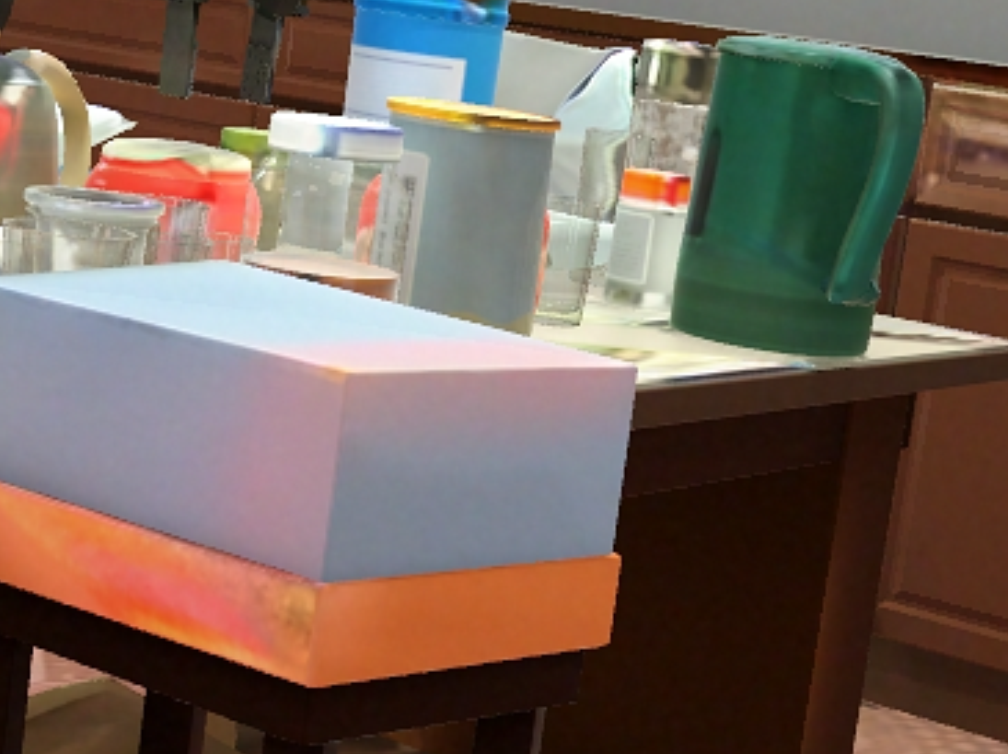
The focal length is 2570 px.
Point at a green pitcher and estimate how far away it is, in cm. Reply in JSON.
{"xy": [829, 150], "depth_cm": 180.1}
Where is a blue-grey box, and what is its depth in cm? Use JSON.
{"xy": [205, 435], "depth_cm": 96.5}
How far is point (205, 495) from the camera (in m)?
0.966
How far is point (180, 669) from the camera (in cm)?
98.2
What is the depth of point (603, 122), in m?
2.237
